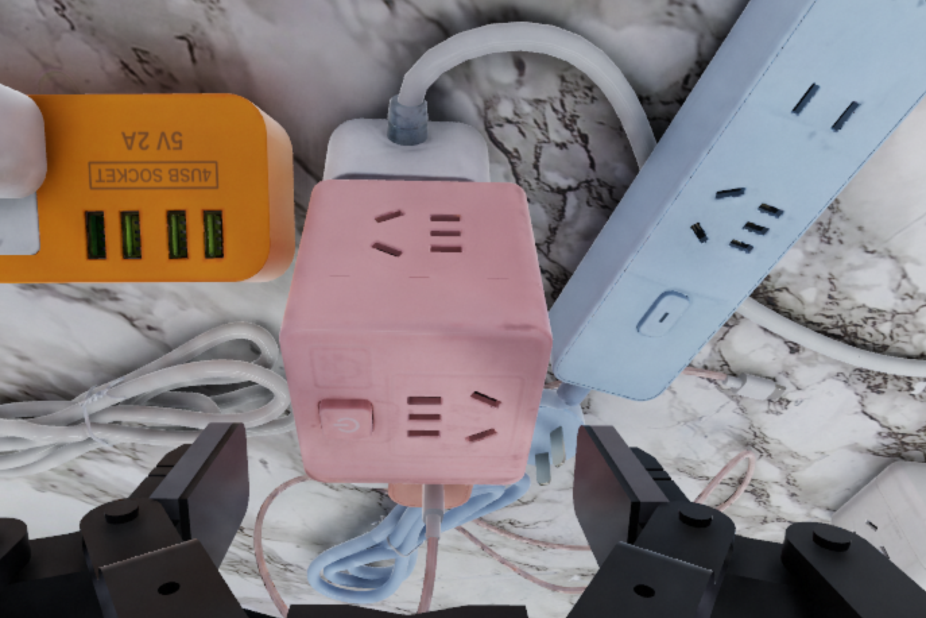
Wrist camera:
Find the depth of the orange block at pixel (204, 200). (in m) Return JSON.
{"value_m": 0.174}
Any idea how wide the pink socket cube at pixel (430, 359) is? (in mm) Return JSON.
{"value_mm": 58}
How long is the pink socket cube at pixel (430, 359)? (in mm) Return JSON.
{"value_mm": 81}
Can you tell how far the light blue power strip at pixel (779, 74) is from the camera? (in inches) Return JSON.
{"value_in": 6.3}
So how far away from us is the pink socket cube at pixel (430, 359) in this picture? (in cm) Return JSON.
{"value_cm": 14.5}
